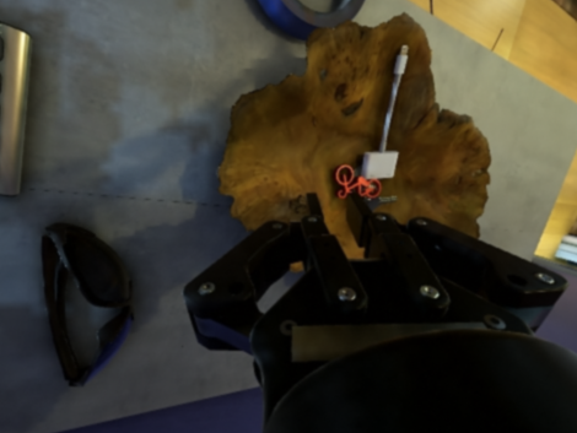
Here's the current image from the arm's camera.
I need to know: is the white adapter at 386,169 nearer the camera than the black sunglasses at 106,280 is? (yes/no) no
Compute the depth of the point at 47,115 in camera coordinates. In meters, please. 0.171 m
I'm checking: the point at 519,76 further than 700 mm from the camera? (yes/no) no
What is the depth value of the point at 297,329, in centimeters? 6.7 cm
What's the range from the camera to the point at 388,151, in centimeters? 25.3 cm
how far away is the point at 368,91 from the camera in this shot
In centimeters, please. 22.1 cm
